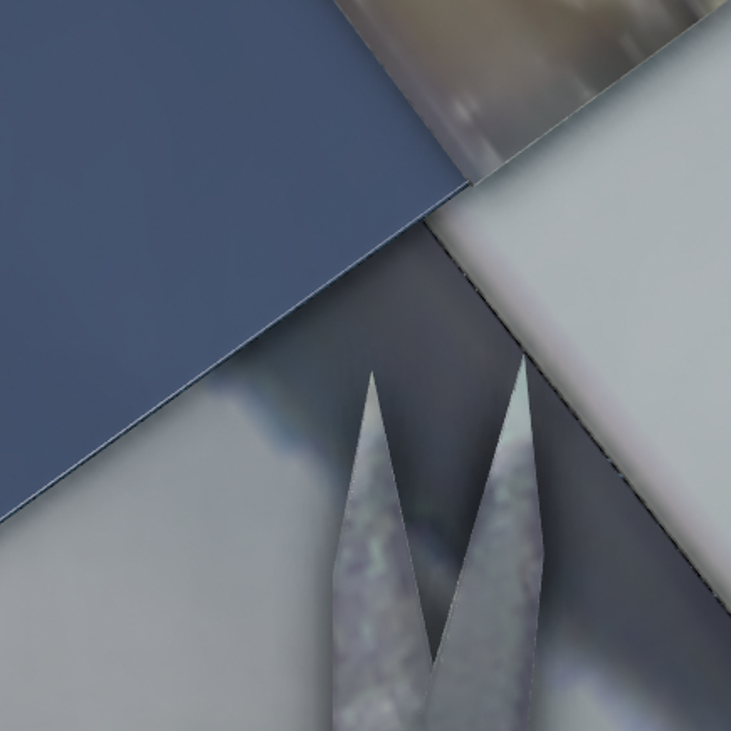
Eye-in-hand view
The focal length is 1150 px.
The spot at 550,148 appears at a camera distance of 0.12m.
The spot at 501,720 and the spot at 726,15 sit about 0.07m from each other.
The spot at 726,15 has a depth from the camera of 0.12m.
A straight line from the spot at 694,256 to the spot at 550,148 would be 0.02m long.
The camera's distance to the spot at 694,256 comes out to 0.12m.
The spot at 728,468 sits 0.12m from the camera.
